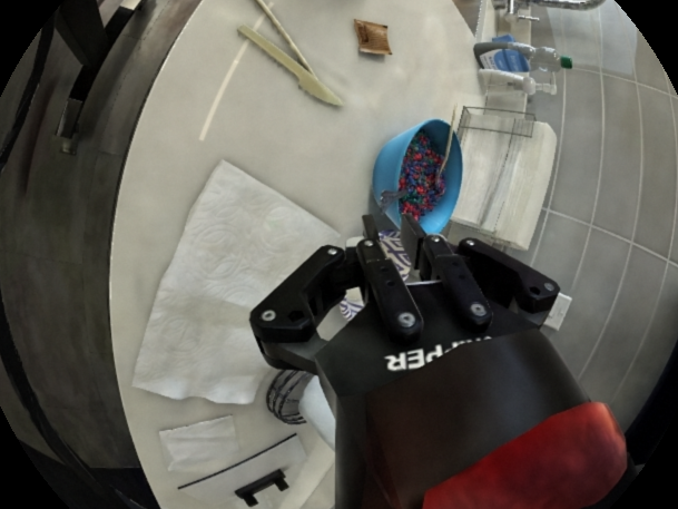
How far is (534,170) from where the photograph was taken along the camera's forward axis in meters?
0.33

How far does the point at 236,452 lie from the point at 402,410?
0.51 m

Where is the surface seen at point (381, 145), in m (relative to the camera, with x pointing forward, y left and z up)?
(0.328, -0.058, 0.150)

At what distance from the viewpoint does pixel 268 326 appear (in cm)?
8.2

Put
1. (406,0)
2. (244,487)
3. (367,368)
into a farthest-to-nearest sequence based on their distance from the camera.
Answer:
(244,487), (406,0), (367,368)

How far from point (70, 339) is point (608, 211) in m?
1.87

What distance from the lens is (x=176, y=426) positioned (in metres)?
0.26

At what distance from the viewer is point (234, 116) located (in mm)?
200

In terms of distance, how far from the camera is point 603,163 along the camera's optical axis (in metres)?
0.30

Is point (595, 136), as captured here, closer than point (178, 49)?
No

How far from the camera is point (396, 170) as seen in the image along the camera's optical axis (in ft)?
0.88

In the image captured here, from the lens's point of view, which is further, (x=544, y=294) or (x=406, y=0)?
(x=406, y=0)

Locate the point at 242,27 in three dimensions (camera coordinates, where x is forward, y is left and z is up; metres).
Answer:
(0.160, 0.090, 0.210)

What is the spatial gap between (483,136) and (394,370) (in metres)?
0.52

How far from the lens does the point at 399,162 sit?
26.7 cm

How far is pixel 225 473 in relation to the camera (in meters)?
0.36

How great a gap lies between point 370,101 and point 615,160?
529 millimetres

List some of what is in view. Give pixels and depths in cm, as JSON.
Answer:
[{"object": "blue bowl", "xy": [385, 167], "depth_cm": 29.6}, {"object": "utensil", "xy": [312, 87], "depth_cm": 23.0}, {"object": "whitish rectangular slab", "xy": [546, 166], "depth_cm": 33.0}, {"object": "white board", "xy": [255, 472], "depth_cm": 41.7}]
